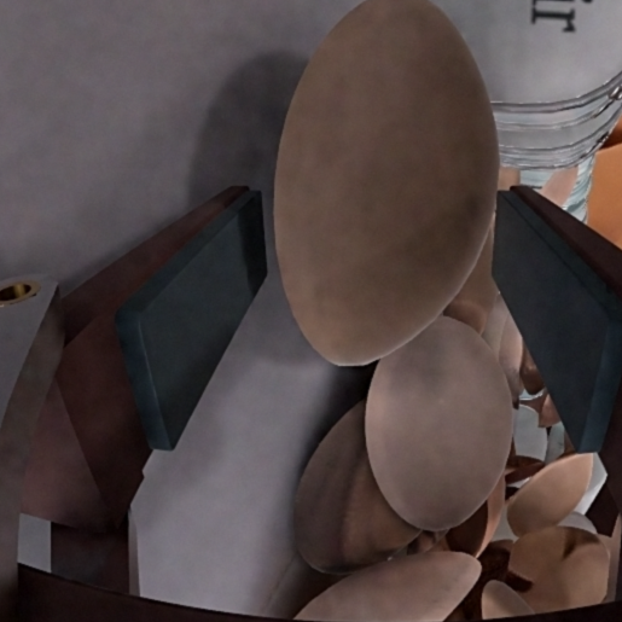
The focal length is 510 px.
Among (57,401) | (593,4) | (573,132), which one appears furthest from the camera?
(573,132)

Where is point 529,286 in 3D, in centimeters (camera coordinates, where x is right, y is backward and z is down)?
(3.5, -7.6, -0.3)

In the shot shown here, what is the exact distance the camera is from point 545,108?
154mm

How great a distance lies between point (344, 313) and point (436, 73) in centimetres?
5.1

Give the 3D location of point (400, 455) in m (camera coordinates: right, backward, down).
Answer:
(0.029, -0.166, 0.050)

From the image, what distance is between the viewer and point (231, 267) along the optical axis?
8.6 centimetres

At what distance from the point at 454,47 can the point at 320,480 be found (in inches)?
5.35

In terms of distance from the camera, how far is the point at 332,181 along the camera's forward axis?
0.083 metres

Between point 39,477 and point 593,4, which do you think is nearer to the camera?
point 39,477

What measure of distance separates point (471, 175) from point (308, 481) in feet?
0.369

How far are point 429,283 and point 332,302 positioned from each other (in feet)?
0.082

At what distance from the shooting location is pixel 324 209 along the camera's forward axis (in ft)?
0.277

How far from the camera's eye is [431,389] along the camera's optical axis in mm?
174

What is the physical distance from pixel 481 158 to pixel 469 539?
0.318 meters

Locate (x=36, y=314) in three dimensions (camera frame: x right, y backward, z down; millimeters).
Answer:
(-24, -40, 1)

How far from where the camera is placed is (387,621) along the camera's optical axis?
0.449 ft

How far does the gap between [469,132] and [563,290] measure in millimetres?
52

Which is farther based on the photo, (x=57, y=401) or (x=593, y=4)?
(x=593, y=4)

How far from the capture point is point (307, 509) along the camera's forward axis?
0.542ft

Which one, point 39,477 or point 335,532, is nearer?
point 39,477

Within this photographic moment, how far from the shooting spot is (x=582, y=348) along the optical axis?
0.053 metres

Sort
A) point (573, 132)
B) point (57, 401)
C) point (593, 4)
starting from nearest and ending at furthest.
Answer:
point (57, 401)
point (593, 4)
point (573, 132)

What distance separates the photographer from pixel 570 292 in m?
0.057
